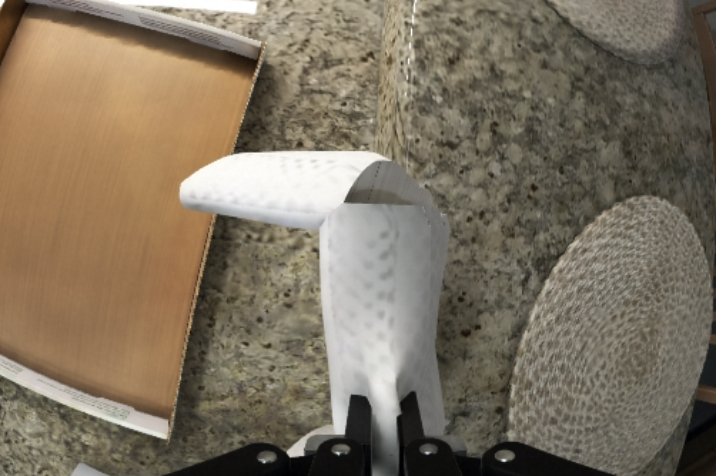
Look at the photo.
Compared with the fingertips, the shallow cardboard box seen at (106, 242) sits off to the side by twenty-eight centimetres left.
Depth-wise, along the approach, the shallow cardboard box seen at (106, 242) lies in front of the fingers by twenty-one centimetres.
